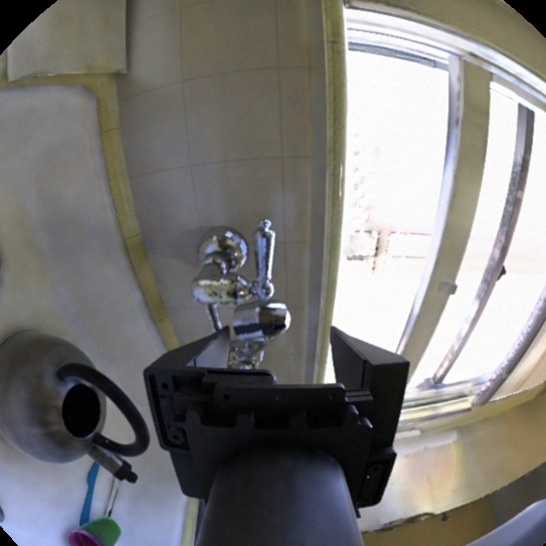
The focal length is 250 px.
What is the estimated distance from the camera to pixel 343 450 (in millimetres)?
80

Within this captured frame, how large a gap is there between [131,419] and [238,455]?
195 mm

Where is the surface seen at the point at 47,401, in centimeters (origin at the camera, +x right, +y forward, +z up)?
(-25.3, 17.3, -13.5)

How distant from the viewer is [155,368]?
98 millimetres

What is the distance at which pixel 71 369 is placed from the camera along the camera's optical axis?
7.60 inches

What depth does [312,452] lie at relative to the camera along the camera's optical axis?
7.6 cm

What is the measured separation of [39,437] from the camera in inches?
5.89

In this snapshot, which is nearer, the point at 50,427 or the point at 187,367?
the point at 187,367

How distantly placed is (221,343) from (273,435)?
3.35 inches

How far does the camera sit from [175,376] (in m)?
0.100

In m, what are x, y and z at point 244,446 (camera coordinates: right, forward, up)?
(-0.011, 0.081, -0.067)

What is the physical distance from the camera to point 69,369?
0.193 m

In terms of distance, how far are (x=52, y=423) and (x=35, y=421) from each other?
2.2 centimetres

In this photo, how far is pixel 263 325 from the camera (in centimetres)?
15.9

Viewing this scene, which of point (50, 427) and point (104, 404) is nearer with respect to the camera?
point (50, 427)

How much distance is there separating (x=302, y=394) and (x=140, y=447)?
253 millimetres

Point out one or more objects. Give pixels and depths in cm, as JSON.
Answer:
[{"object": "metal kettle", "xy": [52, 416], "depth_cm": 17.1}, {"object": "blue plastic knife", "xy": [89, 480], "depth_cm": 26.7}, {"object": "faucet swivel spout", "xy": [252, 324], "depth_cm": 16.2}]

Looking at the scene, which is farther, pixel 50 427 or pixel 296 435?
pixel 50 427
